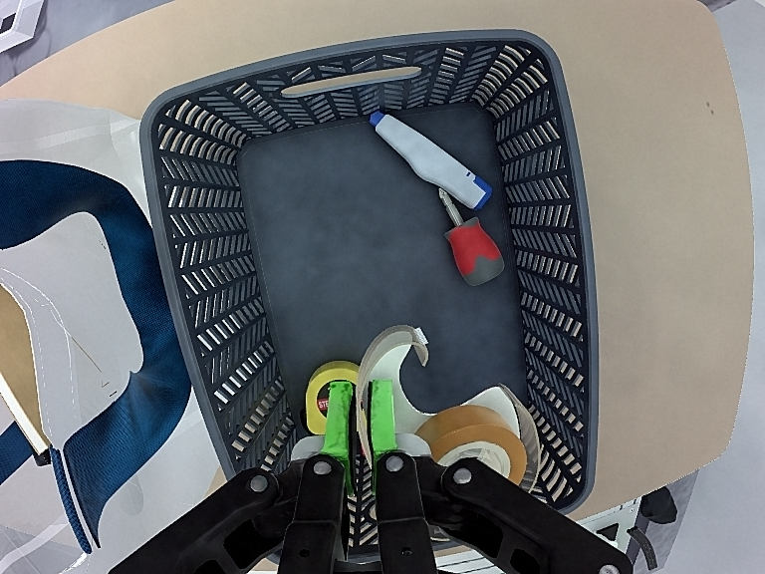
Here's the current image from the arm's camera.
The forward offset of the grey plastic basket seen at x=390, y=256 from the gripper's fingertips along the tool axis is 17.3cm.
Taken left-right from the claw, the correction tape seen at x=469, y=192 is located 8.0cm right.
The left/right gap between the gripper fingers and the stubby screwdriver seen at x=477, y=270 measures 8.1cm right.
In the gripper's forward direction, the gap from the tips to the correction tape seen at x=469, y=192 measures 16.9cm.
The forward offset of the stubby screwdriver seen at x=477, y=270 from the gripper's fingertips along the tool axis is 13.6cm.
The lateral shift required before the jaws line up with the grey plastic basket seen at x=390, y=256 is 2.1cm right.
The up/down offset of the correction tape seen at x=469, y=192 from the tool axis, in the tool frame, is 4.9cm up.
